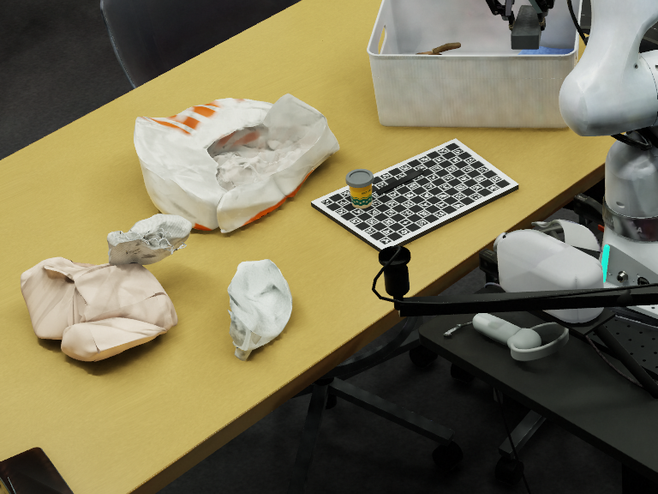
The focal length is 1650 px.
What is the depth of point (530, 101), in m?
3.009
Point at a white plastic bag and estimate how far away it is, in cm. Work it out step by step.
Pixel: (260, 166)
Opposite edges: (144, 183), (337, 140)
Apparent span = sqrt((337 - 144)^2 + (183 - 140)^2) = 198 px
Physical span ≈ 35.7 cm
Distance from the camera = focal length * physical span / apparent span = 1650 * 35.7 / 198 = 297.5 cm
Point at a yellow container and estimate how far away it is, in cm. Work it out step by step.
Pixel: (361, 182)
Opposite edges: (359, 169), (359, 208)
Apparent span = 208 - 169 = 39 px
Physical span ≈ 6.8 cm
Distance from the camera = focal length * physical span / apparent span = 1650 * 6.8 / 39 = 287.7 cm
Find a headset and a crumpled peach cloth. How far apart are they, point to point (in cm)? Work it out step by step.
Headset: pixel (569, 266), depth ≈ 240.5 cm
Crumpled peach cloth: pixel (123, 299), depth ≈ 261.3 cm
Difference across the image ≈ 67.9 cm
Depth difference = 261.3 - 240.5 = 20.8 cm
Straight-line distance = sqrt(difference across the image^2 + depth difference^2) = sqrt(67.9^2 + 20.8^2) = 71.0 cm
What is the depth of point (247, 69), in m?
3.336
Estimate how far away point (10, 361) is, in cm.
263.4
